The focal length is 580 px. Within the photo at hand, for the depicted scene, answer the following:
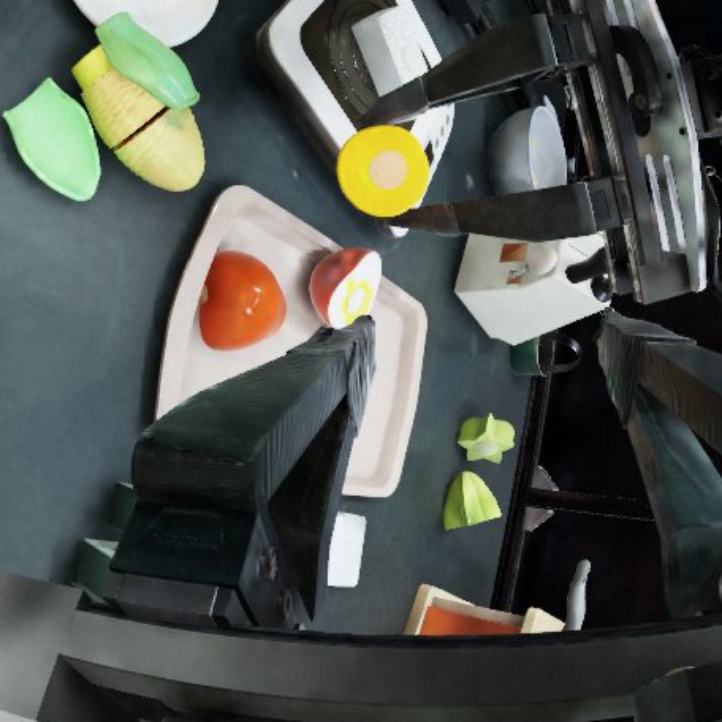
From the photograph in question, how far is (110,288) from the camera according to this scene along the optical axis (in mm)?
252

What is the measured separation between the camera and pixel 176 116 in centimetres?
22.7

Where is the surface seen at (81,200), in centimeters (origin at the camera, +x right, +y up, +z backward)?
(-12.3, 6.7, -22.9)

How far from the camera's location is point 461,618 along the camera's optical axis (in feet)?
1.478

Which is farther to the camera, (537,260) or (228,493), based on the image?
(537,260)

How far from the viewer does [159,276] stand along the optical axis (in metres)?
0.273

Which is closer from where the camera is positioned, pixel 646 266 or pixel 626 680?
pixel 626 680

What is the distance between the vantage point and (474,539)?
1.863 feet

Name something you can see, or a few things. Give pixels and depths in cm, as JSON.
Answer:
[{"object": "dark green cylinder", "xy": [532, 361], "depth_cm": 60.1}]

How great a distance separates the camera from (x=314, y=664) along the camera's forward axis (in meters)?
0.061

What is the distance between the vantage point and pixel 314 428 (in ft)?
0.340

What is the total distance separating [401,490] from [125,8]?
380 mm

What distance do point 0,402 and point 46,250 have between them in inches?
2.60

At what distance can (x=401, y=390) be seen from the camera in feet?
1.428

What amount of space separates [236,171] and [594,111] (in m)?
0.190

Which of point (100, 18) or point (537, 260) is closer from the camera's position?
point (100, 18)

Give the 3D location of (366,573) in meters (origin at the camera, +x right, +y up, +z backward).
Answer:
(0.001, -0.160, -0.421)

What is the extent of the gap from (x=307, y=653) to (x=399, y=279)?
15.45 inches
